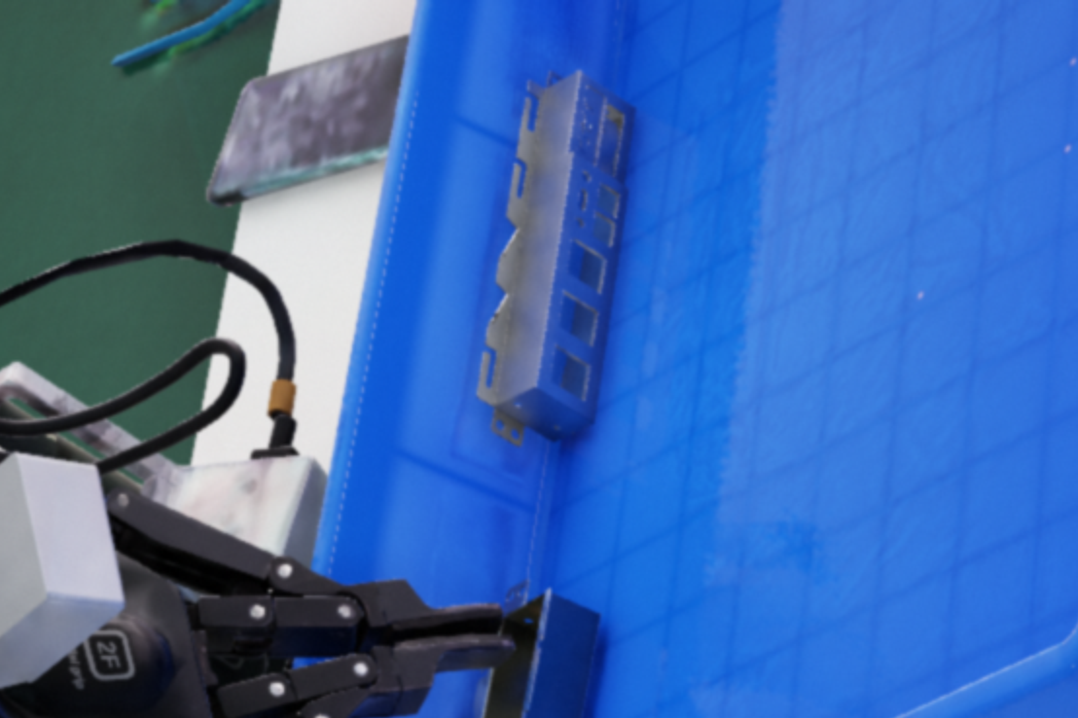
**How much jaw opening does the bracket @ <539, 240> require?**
I'd say 4cm.

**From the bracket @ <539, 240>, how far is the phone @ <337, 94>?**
Close to 80cm.

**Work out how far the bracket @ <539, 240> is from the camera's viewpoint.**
Looks like 129cm.

